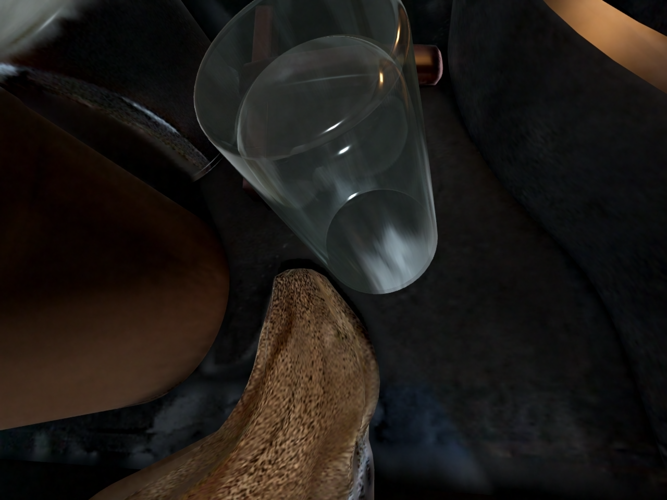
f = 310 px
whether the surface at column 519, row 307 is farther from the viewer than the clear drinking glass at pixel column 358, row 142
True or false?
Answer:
True
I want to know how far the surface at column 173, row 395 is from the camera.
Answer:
0.173 m
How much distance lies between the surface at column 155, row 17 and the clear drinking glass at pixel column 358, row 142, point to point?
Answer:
0.169 m
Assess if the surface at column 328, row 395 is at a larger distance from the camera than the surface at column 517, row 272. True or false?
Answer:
False
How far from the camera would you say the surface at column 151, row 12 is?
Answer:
0.156 m
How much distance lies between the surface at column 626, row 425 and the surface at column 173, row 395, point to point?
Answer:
0.208 m
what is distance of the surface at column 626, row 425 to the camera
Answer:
0.113 m
